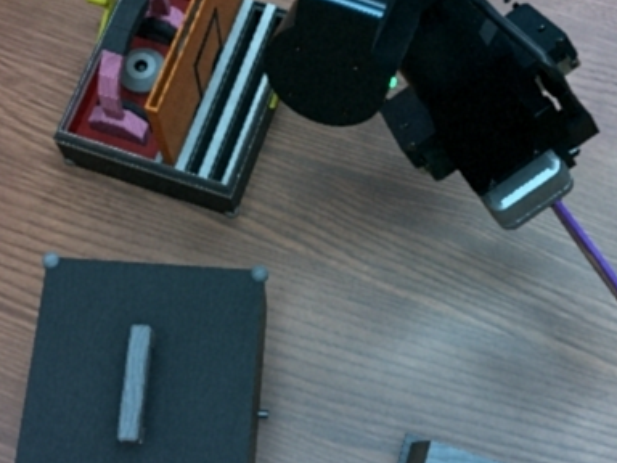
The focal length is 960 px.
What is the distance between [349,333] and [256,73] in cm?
21.2

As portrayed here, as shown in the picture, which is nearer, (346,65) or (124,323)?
(346,65)

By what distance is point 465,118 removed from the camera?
1.536 ft

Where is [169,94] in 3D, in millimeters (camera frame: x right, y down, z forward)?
(-91, -89, 622)

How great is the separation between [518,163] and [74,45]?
464 millimetres

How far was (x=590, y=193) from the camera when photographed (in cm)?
75.2

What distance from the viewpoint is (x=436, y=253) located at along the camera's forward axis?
0.735 meters

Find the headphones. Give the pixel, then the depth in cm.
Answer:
(129, 16), 66.3 cm

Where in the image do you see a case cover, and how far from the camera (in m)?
(126, 430), 0.562 m

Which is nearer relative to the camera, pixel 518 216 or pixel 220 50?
pixel 518 216

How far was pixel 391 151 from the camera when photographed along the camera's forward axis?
2.494 feet

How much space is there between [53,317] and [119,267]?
51 mm

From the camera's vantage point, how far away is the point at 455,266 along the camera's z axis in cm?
73.3

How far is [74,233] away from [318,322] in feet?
0.654

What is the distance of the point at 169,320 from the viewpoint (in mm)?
608

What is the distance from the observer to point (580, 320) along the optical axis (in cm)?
72.1

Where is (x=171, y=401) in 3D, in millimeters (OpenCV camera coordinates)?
(-84, 104, 593)

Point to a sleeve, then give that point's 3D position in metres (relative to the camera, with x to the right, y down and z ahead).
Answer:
[192, 61], at (-0.079, -0.116, 0.650)

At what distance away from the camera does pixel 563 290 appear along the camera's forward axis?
72.8 cm

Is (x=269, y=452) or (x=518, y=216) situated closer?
(x=518, y=216)
